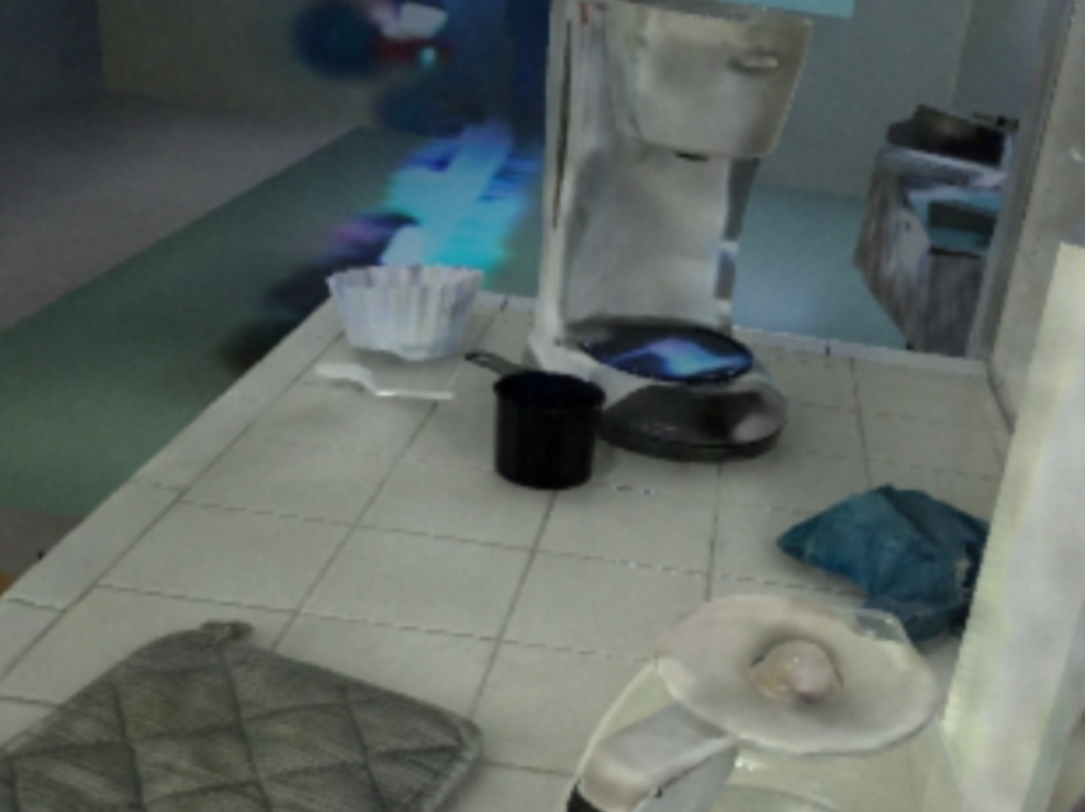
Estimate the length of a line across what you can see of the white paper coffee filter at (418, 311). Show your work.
Real size ≈ 10.6 cm
Endpoints: (340, 311), (472, 311)
Size in the image = 472 - 340 = 132 px
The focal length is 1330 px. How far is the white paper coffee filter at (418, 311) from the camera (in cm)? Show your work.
Distance = focal length × real size / size in the image = 1330 × 10.6 / 132 = 106.8 cm
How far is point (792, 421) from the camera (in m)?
1.087
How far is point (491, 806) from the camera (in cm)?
60.3
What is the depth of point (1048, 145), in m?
1.177
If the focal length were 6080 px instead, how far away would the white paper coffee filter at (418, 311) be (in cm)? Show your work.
Distance = focal length × real size / size in the image = 6080 × 10.6 / 132 = 488.2 cm
